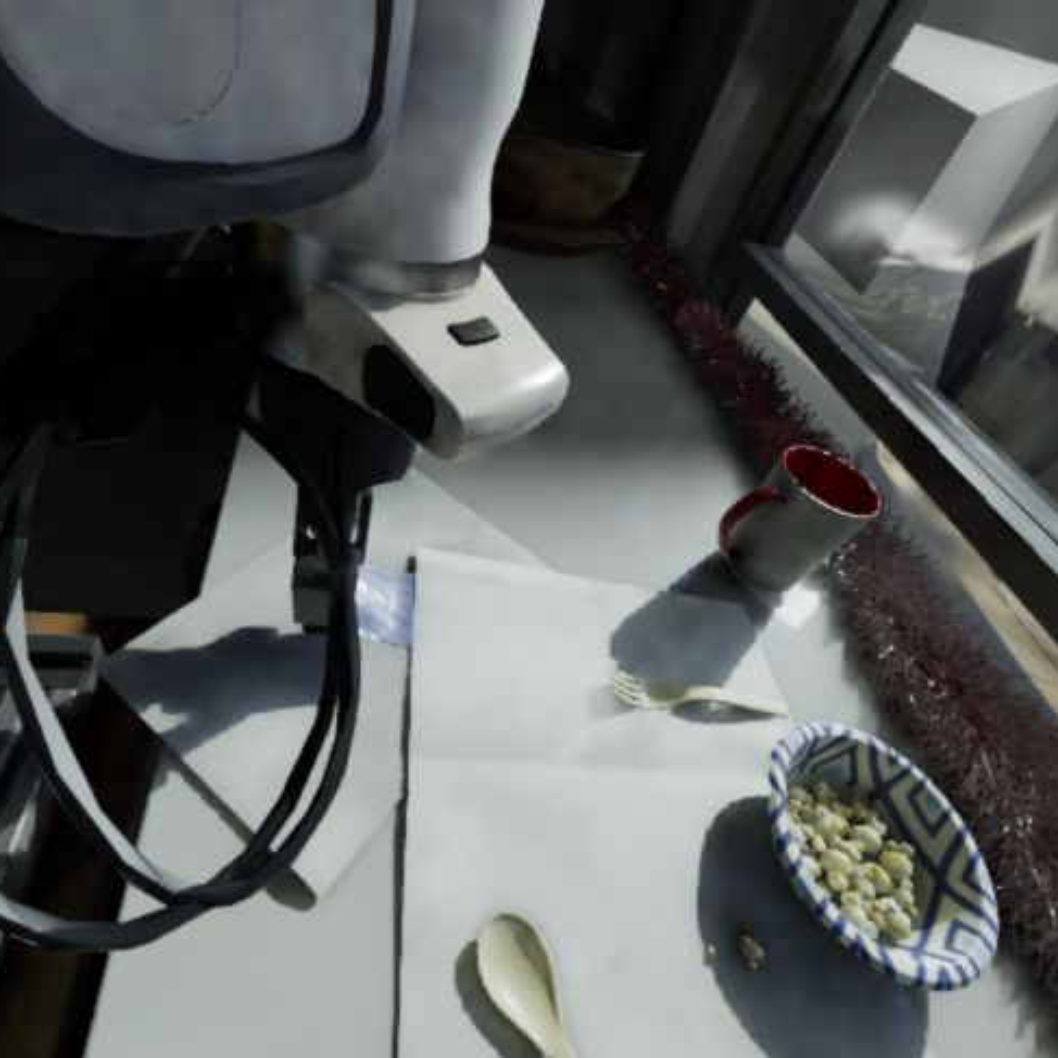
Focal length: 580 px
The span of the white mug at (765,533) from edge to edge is 0.08 m.
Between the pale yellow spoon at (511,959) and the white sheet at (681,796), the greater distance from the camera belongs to the white sheet.
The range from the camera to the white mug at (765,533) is 0.49 m.
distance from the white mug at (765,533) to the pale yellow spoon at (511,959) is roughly 0.37 m
